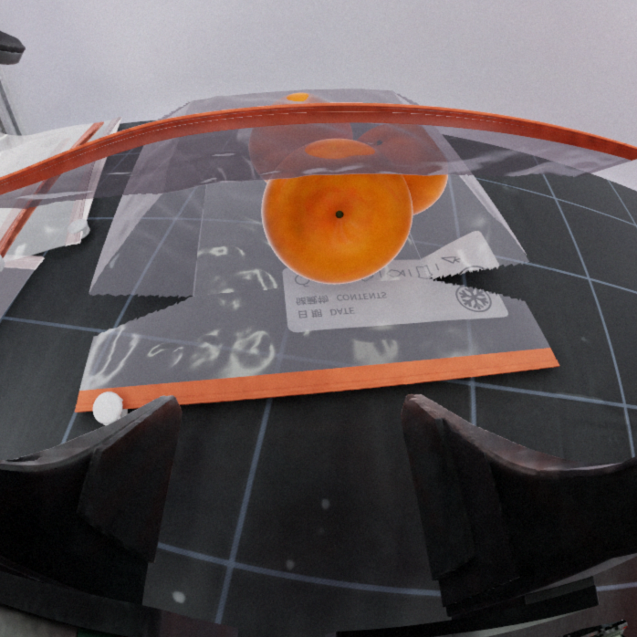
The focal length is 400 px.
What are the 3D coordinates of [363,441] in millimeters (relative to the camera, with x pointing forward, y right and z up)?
(185, 22, -58)

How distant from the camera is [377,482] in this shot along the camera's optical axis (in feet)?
0.566

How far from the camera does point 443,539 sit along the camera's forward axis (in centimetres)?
10.0

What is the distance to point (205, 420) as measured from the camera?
0.190m

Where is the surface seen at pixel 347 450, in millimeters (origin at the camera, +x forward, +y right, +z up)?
(182, 14, -62)

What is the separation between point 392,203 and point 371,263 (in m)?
0.035

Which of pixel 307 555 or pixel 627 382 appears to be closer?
pixel 307 555

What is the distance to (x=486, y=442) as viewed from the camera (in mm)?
91

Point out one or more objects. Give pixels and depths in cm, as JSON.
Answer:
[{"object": "clear bag", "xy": [170, 214], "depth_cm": 26.3}]

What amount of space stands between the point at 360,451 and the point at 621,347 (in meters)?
0.202

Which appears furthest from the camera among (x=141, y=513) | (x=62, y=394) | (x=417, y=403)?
(x=62, y=394)

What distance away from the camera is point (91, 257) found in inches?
10.43

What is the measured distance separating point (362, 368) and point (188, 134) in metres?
0.136

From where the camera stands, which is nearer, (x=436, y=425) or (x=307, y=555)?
(x=436, y=425)

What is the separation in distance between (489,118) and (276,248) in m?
0.134

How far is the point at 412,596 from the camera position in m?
0.139

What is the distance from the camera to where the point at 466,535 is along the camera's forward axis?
0.087 meters

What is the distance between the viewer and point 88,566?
71 millimetres
